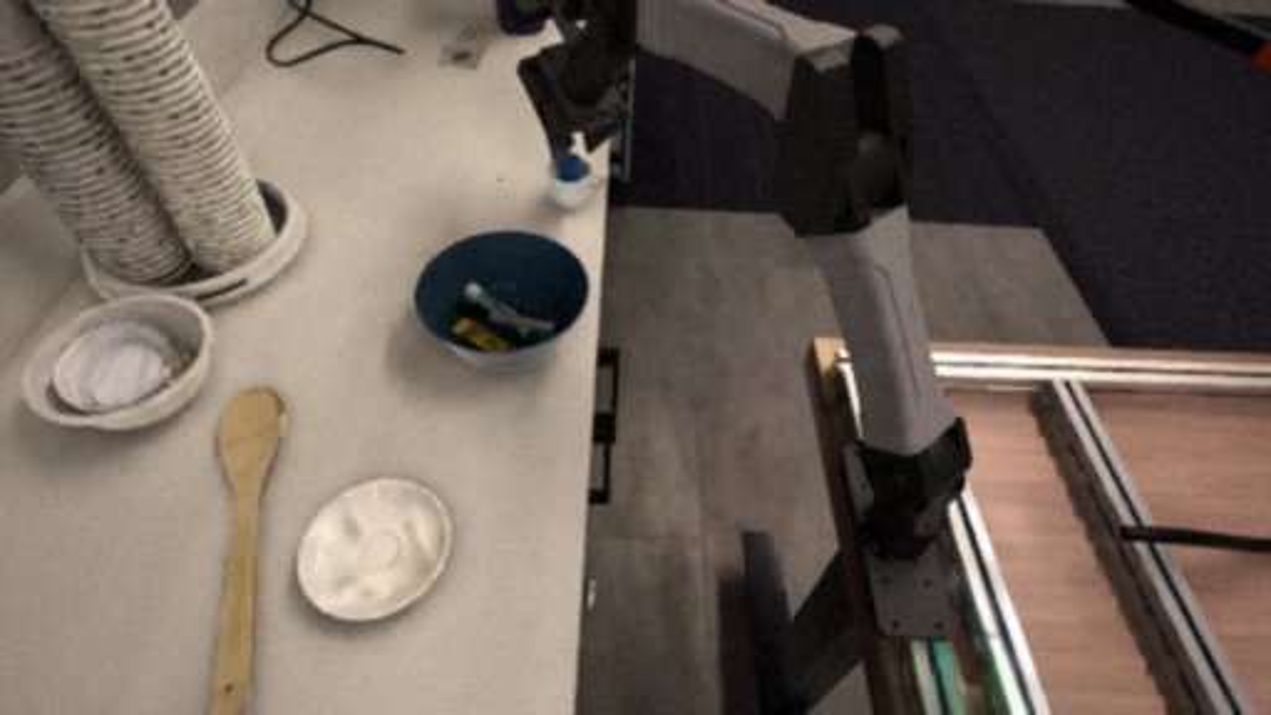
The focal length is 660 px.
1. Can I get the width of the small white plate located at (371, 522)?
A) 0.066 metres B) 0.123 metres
B) 0.123 metres
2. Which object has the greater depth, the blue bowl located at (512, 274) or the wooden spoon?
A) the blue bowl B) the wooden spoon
A) the blue bowl
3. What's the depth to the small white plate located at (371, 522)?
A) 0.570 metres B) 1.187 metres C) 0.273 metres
A) 0.570 metres
